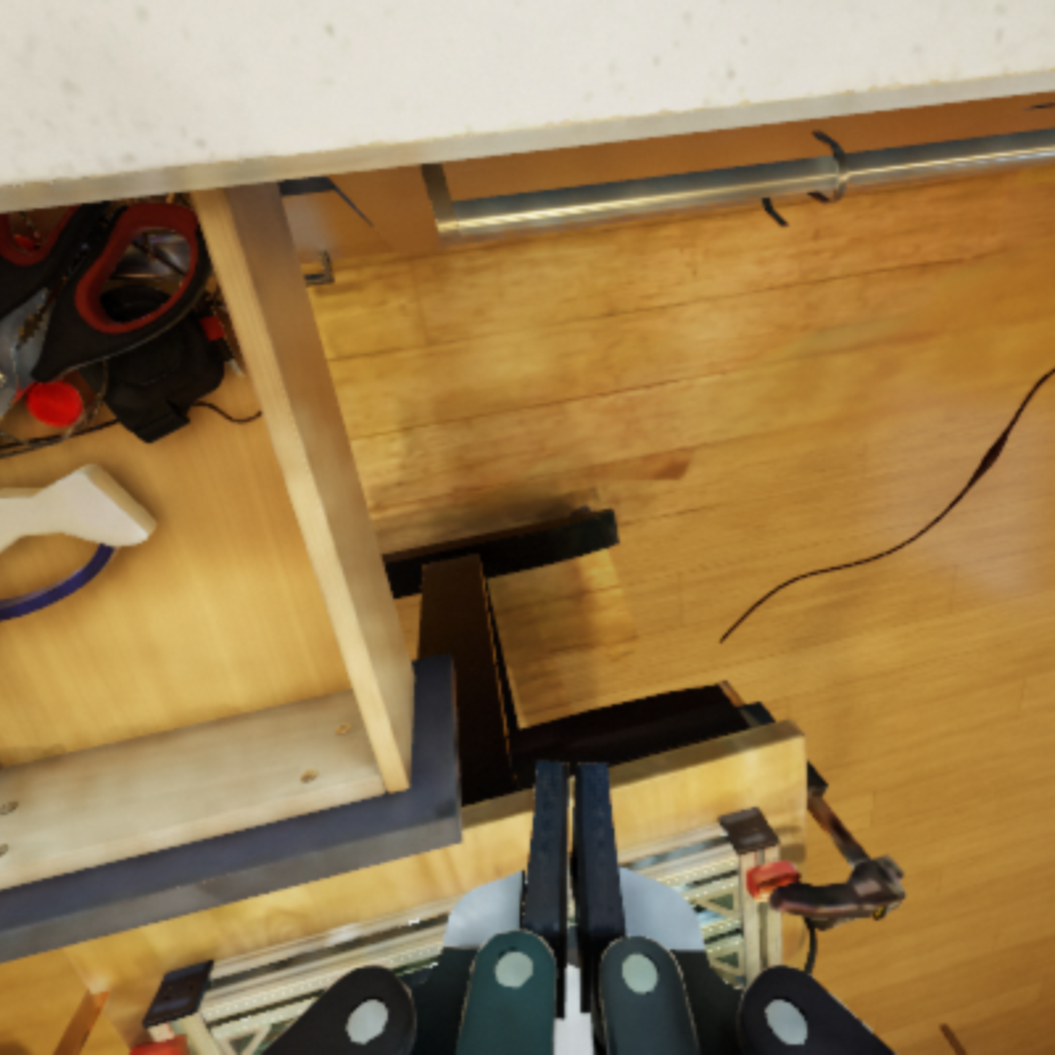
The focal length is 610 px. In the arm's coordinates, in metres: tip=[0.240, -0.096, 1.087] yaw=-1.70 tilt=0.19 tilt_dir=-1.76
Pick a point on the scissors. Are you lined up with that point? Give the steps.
Scissors: pixel (6, 278)
Where the gripper would land: (449, 350)
Error right in the image ~ -0.206 m
Error up in the image ~ 0.106 m
Image right, in the arm's axes = (cos(yaw), sin(yaw)) = (cos(-1.70), sin(-1.70)) = (-0.129, -0.992)
Image up, in the arm's axes = (-sin(yaw), cos(yaw)) = (0.992, -0.129)
Move = error right * image right + error up * image up = -0.206 * (-0.129, -0.992) + 0.106 * (0.992, -0.129) = (0.132, 0.191) m
Target = tip + move = (0.240, -0.096) + (0.132, 0.191) = (0.372, 0.095) m
Length of the move = sqrt(0.132**2 + 0.191**2) = 0.232 m
Lined up (within 0.02 m)? 0.232 >= 0.02, so no
